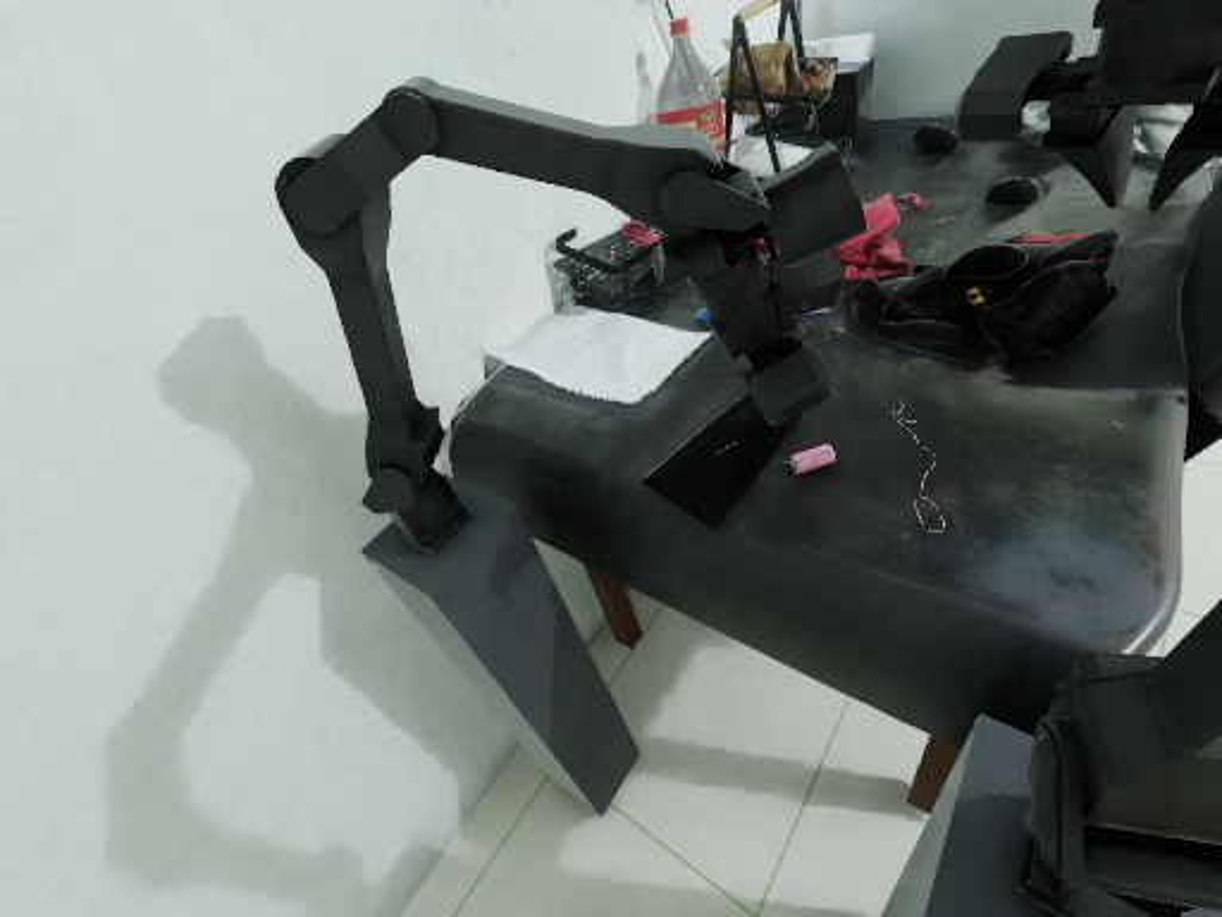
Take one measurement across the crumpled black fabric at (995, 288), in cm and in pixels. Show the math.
Actual size ≈ 13.4 cm
Edge pixels: (984, 246), (1012, 352)
Size in the image = √((1012 − 984)² + (352 − 246)²) = 110 px
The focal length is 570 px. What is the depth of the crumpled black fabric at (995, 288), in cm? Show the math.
Distance from the camera = focal length × actual size ÷ size in the image = 570 × 13.4 ÷ 110 = 69.4 cm
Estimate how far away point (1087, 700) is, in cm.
26.3
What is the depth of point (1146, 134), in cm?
90.8
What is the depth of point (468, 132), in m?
0.370
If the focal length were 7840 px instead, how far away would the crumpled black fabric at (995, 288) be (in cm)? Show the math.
Distance from the camera = focal length × actual size ÷ size in the image = 7840 × 13.4 ÷ 110 = 955.1 cm
